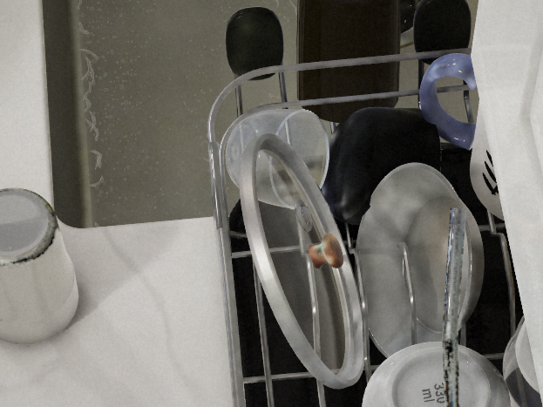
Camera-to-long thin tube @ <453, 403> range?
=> Around 1.02 meters
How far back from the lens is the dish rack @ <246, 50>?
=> Around 1.28 meters
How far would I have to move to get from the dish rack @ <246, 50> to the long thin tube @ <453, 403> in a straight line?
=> Around 0.35 meters
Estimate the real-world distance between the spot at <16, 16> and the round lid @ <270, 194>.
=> Around 0.35 meters
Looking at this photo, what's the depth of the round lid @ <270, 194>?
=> Around 1.17 meters
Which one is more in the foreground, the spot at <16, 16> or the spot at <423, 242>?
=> The spot at <423, 242>
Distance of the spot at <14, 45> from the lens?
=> Around 1.42 meters
